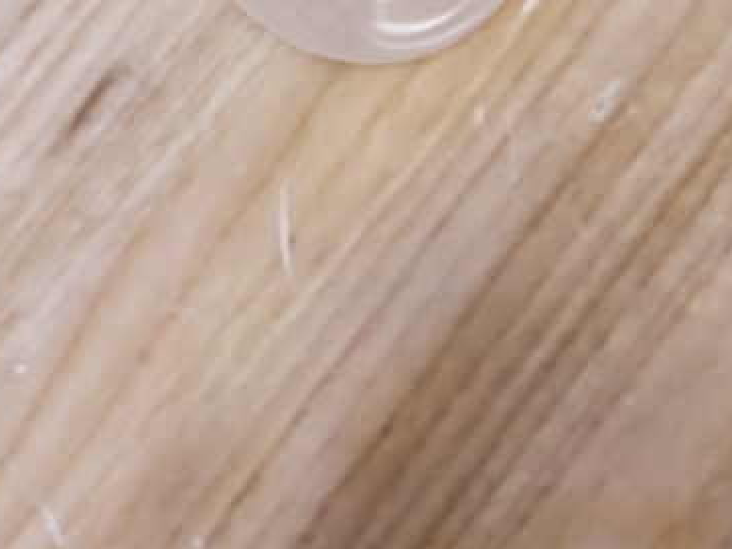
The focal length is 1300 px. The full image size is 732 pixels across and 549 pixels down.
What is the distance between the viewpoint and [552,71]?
0.789ft

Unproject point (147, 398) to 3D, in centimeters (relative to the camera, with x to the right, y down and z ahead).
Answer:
(-4.1, 2.3, 24.4)

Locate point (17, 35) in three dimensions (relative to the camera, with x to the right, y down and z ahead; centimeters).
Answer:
(-6.8, -4.7, 26.2)

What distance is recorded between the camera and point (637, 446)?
0.226m

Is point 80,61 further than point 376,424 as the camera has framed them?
Yes

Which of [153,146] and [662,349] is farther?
[153,146]

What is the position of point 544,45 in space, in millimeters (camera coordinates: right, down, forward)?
(33, -43, 242)

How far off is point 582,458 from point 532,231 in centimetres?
4.2

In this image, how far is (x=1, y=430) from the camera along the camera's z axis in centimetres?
24.9

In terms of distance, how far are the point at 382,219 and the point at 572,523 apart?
0.215 feet

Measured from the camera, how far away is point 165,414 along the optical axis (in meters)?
0.243

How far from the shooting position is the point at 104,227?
252mm

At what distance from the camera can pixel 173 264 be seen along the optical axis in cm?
24.8

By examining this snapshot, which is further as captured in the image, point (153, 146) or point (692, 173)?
point (153, 146)

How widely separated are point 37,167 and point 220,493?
73 millimetres

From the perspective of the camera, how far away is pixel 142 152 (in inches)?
9.96

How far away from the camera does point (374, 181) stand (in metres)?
0.243

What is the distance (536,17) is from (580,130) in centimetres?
2.4

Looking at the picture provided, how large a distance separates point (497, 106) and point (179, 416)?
82 millimetres

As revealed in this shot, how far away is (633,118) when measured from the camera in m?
0.236

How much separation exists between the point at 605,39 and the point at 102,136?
9.8cm
